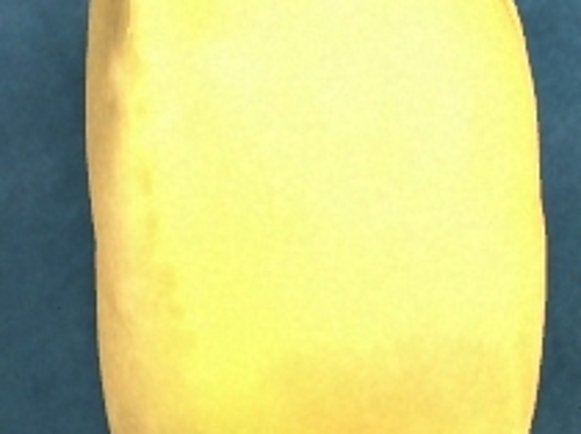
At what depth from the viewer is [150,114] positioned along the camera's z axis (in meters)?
0.186

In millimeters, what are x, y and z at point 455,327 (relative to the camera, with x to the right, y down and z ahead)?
(33, 22, 202)

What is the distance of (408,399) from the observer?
196mm

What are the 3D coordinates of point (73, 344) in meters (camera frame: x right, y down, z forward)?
(-0.060, 0.035, 0.284)

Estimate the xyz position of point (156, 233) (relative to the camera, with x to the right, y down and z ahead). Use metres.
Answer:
(-0.026, 0.003, 0.192)

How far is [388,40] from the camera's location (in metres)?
0.196

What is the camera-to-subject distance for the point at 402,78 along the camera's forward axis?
19.6cm

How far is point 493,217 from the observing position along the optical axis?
20.8 centimetres

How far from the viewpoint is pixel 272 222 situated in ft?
0.632

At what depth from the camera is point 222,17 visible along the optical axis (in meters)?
0.185

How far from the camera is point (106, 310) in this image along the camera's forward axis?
214 mm

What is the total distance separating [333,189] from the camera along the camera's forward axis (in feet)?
0.637
